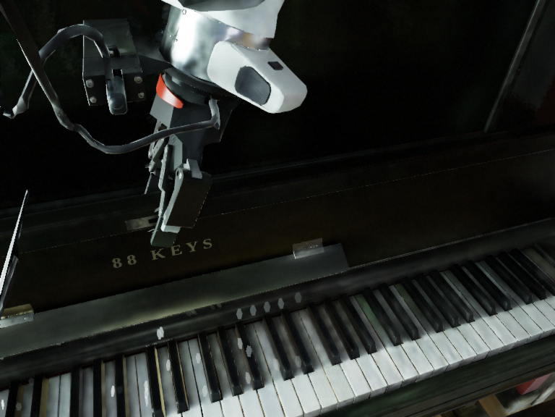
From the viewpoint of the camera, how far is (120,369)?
0.55 m

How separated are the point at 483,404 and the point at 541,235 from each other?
793 millimetres

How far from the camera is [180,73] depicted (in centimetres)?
35.2

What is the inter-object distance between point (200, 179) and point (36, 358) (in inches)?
14.13

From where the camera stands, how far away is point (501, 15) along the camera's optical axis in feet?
1.97

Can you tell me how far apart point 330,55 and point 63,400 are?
1.807 ft

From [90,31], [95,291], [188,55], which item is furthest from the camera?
[95,291]

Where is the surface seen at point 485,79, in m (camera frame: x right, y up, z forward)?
(0.325, 0.201, 0.667)

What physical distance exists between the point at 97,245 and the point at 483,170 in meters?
0.52

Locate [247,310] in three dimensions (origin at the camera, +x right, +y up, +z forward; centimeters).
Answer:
(-4.3, -14.6, 61.1)

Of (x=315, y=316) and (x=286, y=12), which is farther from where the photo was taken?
(x=315, y=316)

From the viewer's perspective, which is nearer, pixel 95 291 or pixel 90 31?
pixel 90 31

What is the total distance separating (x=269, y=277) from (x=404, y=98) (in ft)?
1.10

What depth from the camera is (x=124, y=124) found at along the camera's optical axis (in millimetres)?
526

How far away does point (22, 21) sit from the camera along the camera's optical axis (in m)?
0.13

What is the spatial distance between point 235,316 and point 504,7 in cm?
57.2

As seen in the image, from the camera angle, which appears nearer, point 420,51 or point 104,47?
point 104,47

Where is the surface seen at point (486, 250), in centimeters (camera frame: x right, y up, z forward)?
(35.4, -7.2, 72.3)

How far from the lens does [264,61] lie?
348 millimetres

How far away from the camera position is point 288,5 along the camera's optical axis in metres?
0.50

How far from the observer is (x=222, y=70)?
1.108ft

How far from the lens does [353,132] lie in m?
0.65

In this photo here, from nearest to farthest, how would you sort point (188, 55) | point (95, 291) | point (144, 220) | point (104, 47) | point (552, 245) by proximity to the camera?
point (104, 47) → point (188, 55) → point (144, 220) → point (95, 291) → point (552, 245)
